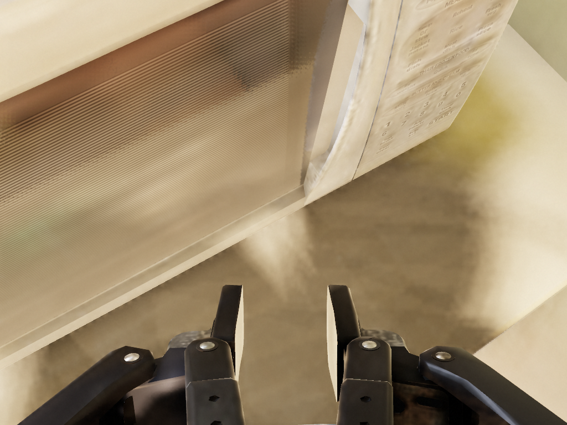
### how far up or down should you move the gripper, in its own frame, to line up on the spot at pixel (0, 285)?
Down: 1.7 inches.

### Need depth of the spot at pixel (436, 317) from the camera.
Roughly 19.0 inches.

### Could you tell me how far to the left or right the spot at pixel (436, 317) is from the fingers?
Right: 4.3 inches.

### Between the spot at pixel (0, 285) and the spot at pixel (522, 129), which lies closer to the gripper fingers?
The spot at pixel (0, 285).

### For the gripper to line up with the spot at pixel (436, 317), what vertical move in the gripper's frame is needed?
Down: 5.1 inches.

